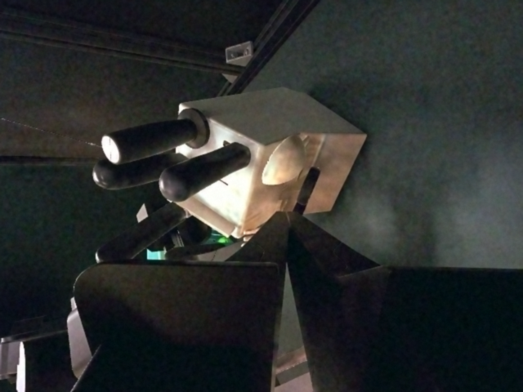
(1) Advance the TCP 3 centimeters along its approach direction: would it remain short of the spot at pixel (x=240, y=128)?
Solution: Yes.
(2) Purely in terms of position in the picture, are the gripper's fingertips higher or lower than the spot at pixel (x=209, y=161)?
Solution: Lower.
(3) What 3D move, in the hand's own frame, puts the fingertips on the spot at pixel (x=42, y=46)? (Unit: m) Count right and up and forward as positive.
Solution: [-0.268, 0.091, 0.257]
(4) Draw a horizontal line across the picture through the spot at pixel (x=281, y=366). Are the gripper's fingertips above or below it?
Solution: Above.
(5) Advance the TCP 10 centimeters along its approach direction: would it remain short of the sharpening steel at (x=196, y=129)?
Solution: No.
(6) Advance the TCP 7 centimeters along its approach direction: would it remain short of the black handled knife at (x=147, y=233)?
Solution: No.
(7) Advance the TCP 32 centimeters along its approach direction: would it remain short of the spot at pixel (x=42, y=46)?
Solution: No.
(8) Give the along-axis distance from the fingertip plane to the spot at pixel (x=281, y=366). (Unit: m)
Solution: 0.005
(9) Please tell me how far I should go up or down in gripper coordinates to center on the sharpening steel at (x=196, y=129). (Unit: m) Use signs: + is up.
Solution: 0.029
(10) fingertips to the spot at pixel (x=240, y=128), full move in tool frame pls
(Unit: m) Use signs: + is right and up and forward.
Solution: [-0.022, 0.029, 0.059]
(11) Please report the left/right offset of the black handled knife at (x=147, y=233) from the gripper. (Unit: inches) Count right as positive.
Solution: -3.0
